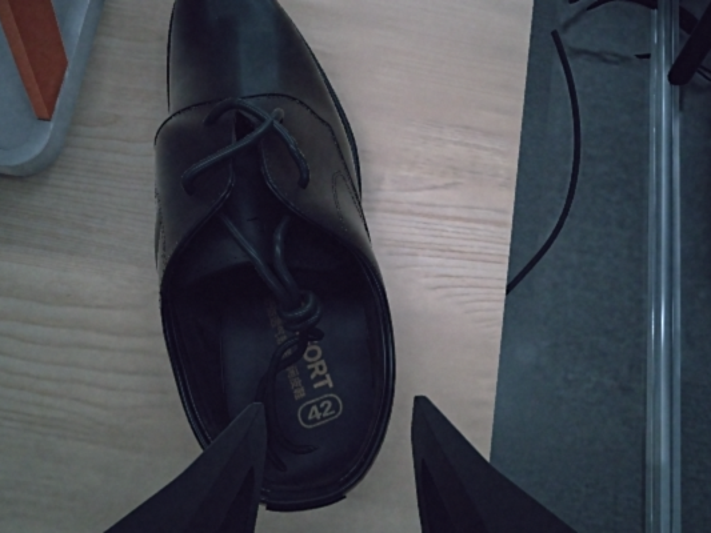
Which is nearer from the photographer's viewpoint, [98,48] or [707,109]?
[98,48]

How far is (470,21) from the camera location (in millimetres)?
279

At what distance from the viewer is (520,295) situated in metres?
0.986

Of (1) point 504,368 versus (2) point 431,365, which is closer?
(2) point 431,365

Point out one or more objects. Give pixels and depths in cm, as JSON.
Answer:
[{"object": "black leather shoe", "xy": [243, 325], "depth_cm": 19.6}]

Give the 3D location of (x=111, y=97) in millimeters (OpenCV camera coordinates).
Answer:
(-146, -101, 249)

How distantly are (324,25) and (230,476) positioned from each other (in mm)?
274

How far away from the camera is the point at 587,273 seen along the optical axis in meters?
1.009

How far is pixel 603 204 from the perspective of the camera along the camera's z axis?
1.045 metres

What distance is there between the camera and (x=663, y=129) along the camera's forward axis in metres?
1.033

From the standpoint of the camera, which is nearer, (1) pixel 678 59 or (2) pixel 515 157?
(2) pixel 515 157

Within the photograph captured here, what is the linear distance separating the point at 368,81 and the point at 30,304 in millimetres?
235

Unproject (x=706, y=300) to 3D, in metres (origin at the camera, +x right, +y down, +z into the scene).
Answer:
(0.877, 0.085, 1.023)

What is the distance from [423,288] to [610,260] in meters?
0.977

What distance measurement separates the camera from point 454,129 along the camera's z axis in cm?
26.4

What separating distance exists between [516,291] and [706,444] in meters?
0.565

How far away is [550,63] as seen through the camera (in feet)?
3.617

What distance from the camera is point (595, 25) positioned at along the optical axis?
1.135 meters
